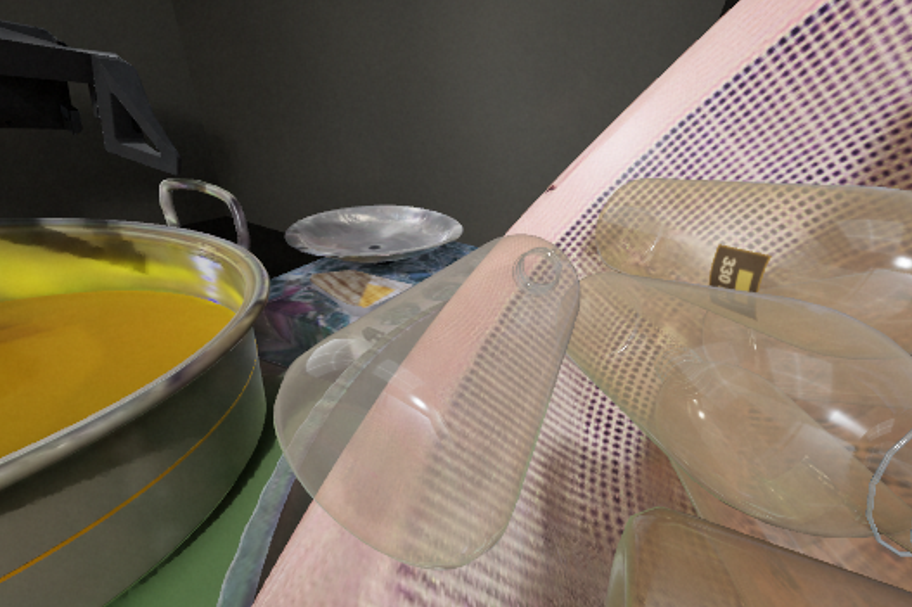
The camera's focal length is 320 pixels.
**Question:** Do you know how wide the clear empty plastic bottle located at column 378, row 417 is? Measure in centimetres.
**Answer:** 5.5

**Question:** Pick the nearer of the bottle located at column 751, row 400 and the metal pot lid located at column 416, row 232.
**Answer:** bottle

